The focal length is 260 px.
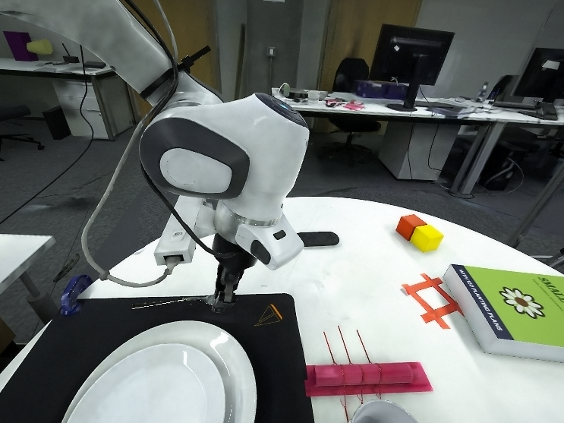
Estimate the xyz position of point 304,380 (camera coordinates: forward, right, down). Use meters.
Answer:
(0.405, 0.035, 0.263)

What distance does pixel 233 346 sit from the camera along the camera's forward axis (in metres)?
0.415

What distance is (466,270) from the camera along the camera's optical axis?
572mm

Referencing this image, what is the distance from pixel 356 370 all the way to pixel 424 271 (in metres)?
0.336

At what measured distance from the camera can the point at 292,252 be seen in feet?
1.096

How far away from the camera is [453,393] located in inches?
16.02

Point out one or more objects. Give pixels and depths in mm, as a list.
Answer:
- black flat case (332, 236): 691 mm
- green book (530, 301): 515 mm
- pink roll (414, 379): 418 mm
- red cube (408, 230): 707 mm
- red tape strips (429, 317): 518 mm
- yellow cube (429, 235): 659 mm

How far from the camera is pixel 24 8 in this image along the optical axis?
0.719ft

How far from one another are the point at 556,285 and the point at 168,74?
825mm

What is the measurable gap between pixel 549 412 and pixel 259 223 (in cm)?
52.6

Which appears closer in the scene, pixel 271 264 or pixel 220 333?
pixel 271 264

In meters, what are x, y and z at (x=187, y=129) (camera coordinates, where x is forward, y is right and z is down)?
(0.248, -0.090, -0.078)

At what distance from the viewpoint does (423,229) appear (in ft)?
2.227

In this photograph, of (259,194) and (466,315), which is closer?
(259,194)

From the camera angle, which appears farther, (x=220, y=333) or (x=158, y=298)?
(x=158, y=298)

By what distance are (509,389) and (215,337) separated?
479 mm

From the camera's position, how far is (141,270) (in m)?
0.564

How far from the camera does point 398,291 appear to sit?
22.28 inches
